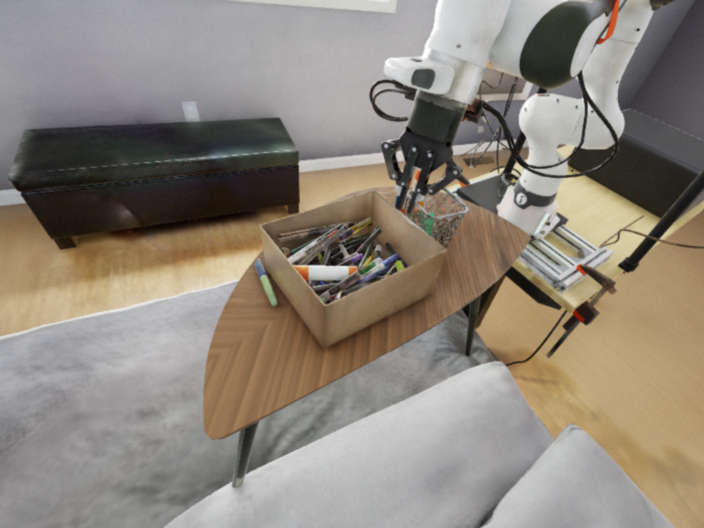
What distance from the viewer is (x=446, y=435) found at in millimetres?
766

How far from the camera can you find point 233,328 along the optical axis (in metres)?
0.58

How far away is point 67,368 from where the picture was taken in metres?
1.03

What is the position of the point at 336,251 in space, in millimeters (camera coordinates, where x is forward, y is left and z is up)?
(667, 24, 22)

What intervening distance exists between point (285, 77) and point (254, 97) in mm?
217

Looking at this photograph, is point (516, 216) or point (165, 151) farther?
point (165, 151)

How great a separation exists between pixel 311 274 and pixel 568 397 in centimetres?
156.4

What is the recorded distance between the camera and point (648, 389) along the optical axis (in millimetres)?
1616

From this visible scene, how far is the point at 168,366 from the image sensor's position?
1.04 m

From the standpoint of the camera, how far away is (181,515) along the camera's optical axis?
2.409 ft

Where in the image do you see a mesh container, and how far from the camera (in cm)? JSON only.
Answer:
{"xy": [439, 237], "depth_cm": 69.7}

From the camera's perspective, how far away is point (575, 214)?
1262 mm

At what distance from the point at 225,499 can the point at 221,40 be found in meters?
2.05

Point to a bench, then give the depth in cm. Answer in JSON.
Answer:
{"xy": [192, 179], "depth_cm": 191.7}

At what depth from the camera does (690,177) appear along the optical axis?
113.9 cm

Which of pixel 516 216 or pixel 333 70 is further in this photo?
pixel 333 70

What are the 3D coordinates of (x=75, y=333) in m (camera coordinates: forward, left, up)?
(1.121, 0.782, -0.199)

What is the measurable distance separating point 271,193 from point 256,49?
30.26 inches

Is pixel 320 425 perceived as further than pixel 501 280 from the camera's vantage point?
No
